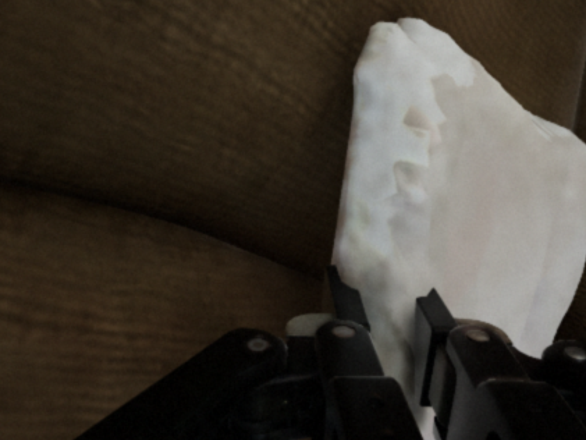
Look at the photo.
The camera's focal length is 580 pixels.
How much depth separates pixel x=242, y=417 from pixel x=151, y=135? [millimetres] In this image, pixel x=151, y=135 is behind pixel x=242, y=417 by roughly 33 millimetres.
Which one is closer to the lens, pixel x=531, y=217 or pixel x=184, y=375, in this image? Between pixel x=184, y=375 and pixel x=531, y=217, the nearer to the camera turns out to be pixel x=184, y=375.
depth from camera for pixel x=408, y=386
[millimetres] The depth of pixel x=408, y=386 is 144 millimetres.
Depth reading at pixel x=144, y=135? [millimetres] Pixel x=144, y=135 appears at a camera distance of 148 millimetres.
How far apart are pixel x=184, y=375 and pixel x=151, y=135 in real space, point to point? [millimetres] The distance separating pixel x=184, y=375 and pixel x=151, y=135 is roughly 69 millimetres.
Work out how far pixel x=128, y=217 is from the camera's viewpoint. [millimetres] The camera depth at pixel x=128, y=217 is 163 millimetres.
